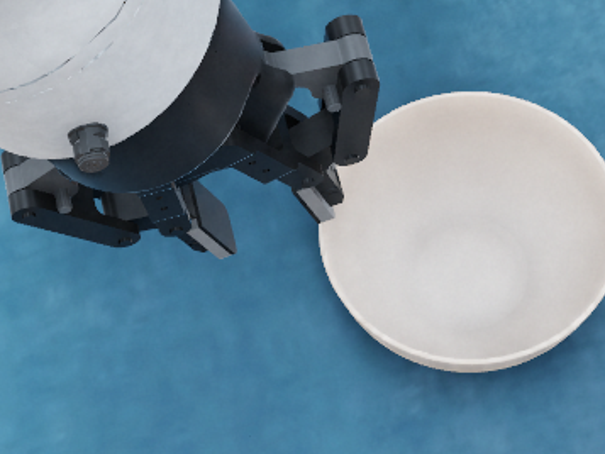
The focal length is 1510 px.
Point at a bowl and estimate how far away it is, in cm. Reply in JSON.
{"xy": [500, 209], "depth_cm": 64.4}
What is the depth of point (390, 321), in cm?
62.8
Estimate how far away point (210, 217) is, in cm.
56.8
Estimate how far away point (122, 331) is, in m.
0.67
